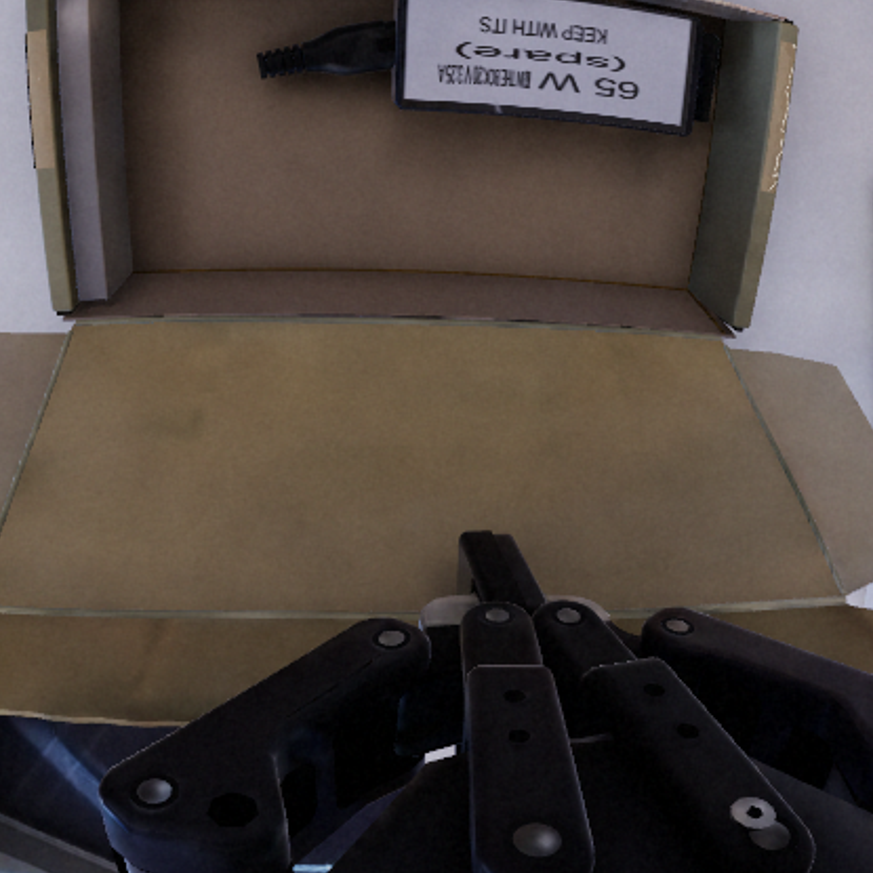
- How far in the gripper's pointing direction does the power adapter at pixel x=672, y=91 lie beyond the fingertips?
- 10.5 centimetres
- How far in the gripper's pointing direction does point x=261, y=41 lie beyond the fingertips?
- 13.4 centimetres
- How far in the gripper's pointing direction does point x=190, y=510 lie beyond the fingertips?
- 4.3 centimetres
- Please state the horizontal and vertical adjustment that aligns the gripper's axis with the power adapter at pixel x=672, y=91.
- Right by 8.6 centimetres / up by 12.8 centimetres
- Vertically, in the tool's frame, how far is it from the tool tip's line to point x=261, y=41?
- Up by 14.6 centimetres
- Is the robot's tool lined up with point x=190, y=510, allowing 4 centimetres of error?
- No
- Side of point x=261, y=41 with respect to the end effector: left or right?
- Left
